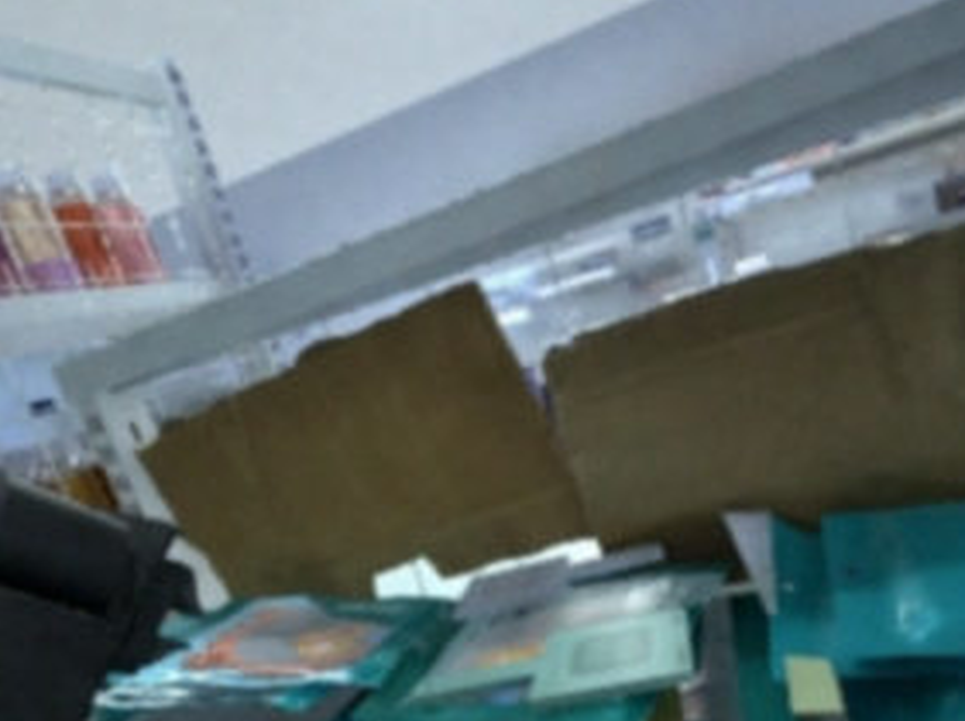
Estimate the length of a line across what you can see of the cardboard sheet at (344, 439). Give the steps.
Real size ~ 23.1 cm
Endpoints: (307, 347), (397, 569)
Apparent size = sqrt((397 - 307)**2 + (569 - 347)**2) = 240 px
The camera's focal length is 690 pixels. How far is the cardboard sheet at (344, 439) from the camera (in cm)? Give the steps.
Depth = focal length * real size / apparent size = 690 * 23.1 / 240 = 66.4 cm
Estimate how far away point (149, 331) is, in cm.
65.0
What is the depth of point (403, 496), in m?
0.649
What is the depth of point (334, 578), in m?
0.707
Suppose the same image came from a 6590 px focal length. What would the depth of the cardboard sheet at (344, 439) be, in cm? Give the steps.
Depth = focal length * real size / apparent size = 6590 * 23.1 / 240 = 634.3 cm
